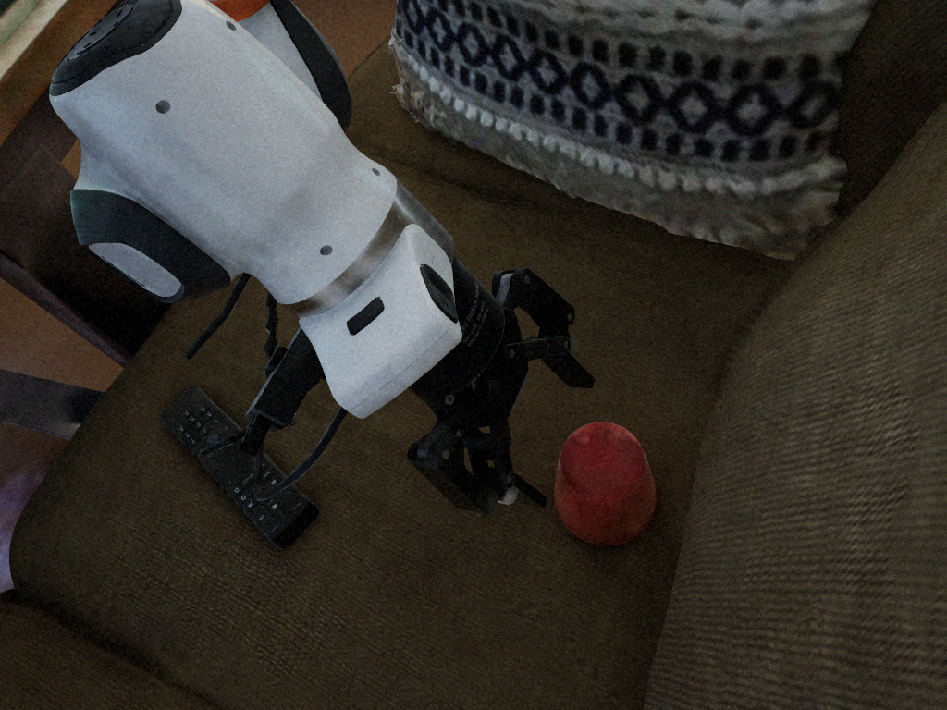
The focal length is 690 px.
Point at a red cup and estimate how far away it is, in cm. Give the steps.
Position in the image: (592, 492)
Edge pixels: (554, 483), (654, 483)
Apparent size = 654 - 554 = 100 px
Real size ≈ 7.1 cm
Depth = focal length × real size / apparent size = 690 × 7.1 / 100 = 49.0 cm
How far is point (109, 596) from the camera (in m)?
0.582
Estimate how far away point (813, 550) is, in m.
0.261
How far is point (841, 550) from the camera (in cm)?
24.6
